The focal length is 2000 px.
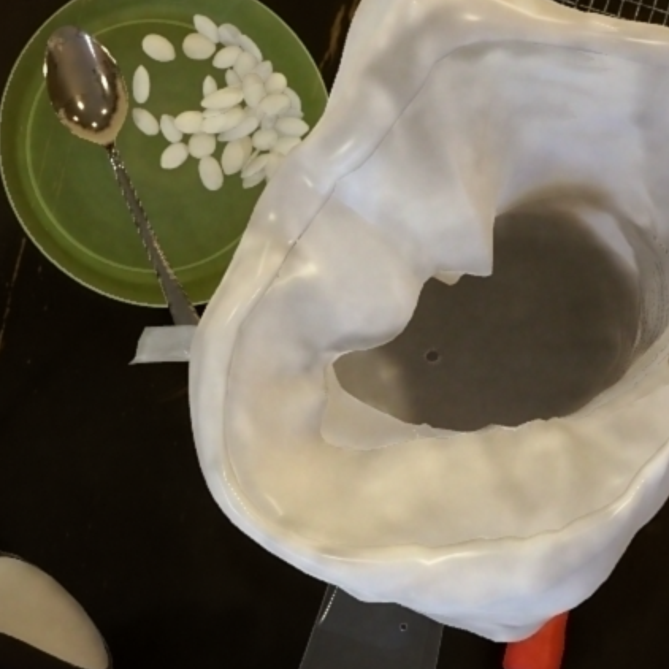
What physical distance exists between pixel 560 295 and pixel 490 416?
7.5 cm

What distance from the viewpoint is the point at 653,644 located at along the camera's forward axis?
44.07 inches

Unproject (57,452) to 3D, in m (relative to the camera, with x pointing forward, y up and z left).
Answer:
(1.105, -0.065, 0.153)

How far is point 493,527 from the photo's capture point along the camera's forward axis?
2.618ft

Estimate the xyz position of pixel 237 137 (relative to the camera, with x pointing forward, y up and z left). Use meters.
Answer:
(1.118, 0.110, 0.054)

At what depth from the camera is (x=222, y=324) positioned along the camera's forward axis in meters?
0.775

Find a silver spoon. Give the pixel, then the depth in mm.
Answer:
(95, 78), 1115 mm

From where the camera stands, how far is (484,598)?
2.606ft

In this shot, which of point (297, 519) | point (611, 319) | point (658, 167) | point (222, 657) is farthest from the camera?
point (222, 657)

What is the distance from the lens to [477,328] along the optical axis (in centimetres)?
108.5

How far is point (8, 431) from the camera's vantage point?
1.104 meters

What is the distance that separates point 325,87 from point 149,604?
0.306 m

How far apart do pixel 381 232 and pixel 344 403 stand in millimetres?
125

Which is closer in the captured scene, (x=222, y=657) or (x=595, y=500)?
(x=595, y=500)

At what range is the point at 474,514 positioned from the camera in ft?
2.623

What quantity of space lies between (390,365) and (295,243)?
298 millimetres

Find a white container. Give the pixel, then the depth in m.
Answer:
(626, 263), 0.961 m

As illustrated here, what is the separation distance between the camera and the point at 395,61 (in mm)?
768

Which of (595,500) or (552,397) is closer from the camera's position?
(595,500)
